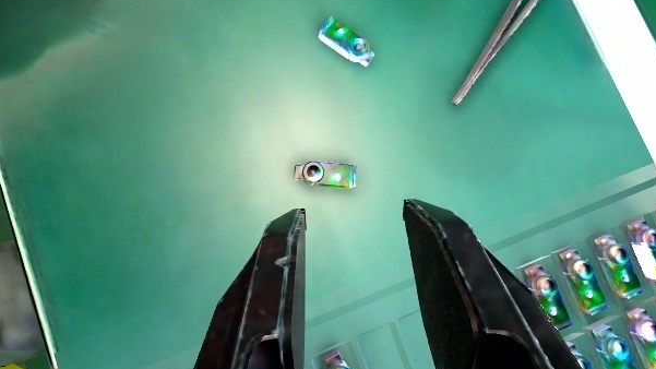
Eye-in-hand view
<question>How far does the camera sit from the tweezers at column 490, row 50 (millimeters)? Leave out the unit.</question>
<answer>214</answer>
<question>Give me the range from the camera to point column 15, row 337. I need it in millimeters. Leave out the unit.</question>
<answer>258</answer>
<question>Say the depth of point column 12, row 254. I need it in millimeters. Leave out the unit.</question>
<answer>270</answer>
<question>Estimate the distance from the camera to point column 415, row 239. I need it in millimeters. Leave out the unit.</question>
<answer>92</answer>
<question>Straight-line distance, the tweezers at column 490, row 50 to point column 443, row 250 (millimeters)? Leave out the unit.</question>
<answer>186</answer>
<question>how far is it point column 15, row 337 to point column 415, row 272
I need it in millimeters. Leave out the unit.</question>
<answer>308</answer>
<question>depth check: point column 443, row 250 vs point column 342, row 181, which is farther</question>
<answer>point column 342, row 181</answer>
<question>does the camera sit more than 90mm from point column 617, row 276
(Y/N)</question>
<answer>Y</answer>
